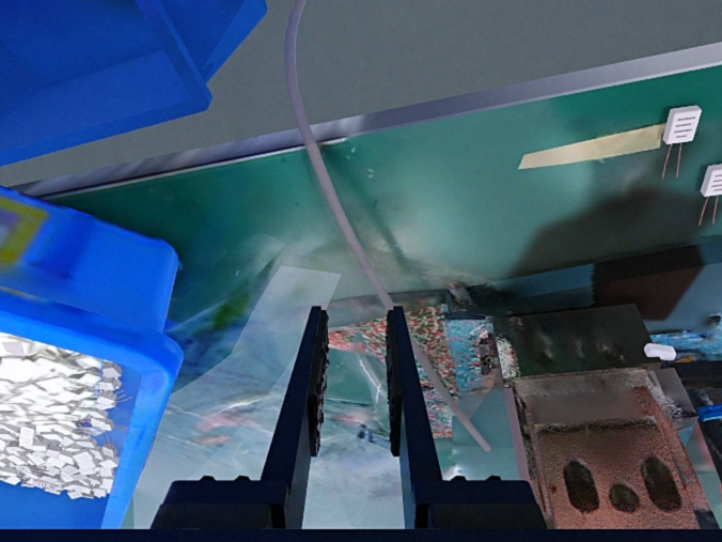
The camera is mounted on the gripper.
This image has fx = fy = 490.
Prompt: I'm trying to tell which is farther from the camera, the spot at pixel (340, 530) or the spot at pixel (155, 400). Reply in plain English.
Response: Of the spot at pixel (340, 530) and the spot at pixel (155, 400), the one sitting further away is the spot at pixel (155, 400).

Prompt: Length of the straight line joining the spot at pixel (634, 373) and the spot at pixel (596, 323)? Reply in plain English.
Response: The estimated distance from the spot at pixel (596, 323) to the spot at pixel (634, 373) is 3.0 cm.

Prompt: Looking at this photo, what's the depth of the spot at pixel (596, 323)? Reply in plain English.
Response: The camera sees the spot at pixel (596, 323) at a depth of 25.6 cm.

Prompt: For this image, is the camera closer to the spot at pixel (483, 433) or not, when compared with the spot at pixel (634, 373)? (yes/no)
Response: No.

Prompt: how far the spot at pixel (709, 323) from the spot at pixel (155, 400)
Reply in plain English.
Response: The distance of the spot at pixel (709, 323) from the spot at pixel (155, 400) is about 29.4 cm.

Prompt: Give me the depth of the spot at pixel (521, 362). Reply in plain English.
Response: From where the picture was taken, the spot at pixel (521, 362) is about 25.1 cm away.

